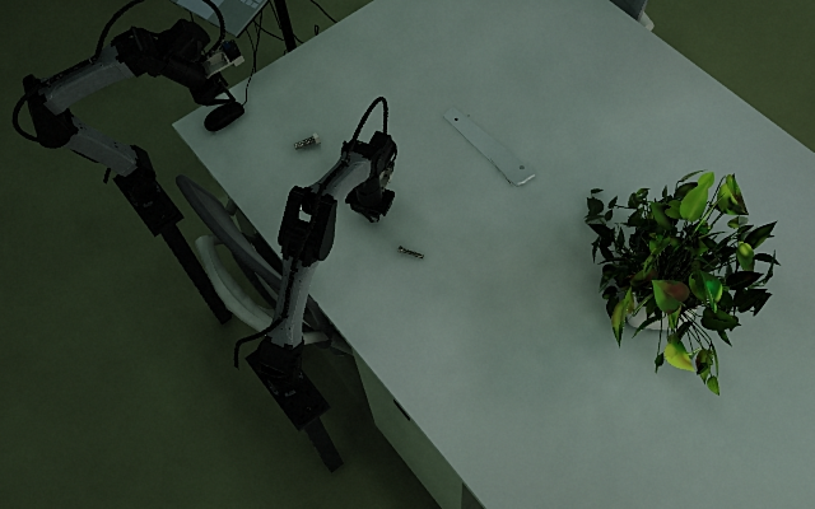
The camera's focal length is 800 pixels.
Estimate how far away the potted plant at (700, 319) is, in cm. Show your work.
Real size ≈ 41.0 cm
Edge pixels: (674, 191), (716, 394)
Size in pixels = sqrt((716 - 674)^2 + (394 - 191)^2) = 207 px
Depth = focal length * real size / size in pixels = 800 * 41.0 / 207 = 158.5 cm
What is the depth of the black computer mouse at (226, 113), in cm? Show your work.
Real size ≈ 11.2 cm
Edge pixels: (205, 128), (240, 104)
Size in pixels = sqrt((240 - 205)^2 + (128 - 104)^2) = 42 px
Depth = focal length * real size / size in pixels = 800 * 11.2 / 42 = 213.3 cm
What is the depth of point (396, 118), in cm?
208.0
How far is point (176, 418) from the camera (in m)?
2.497
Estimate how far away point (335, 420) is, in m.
2.467
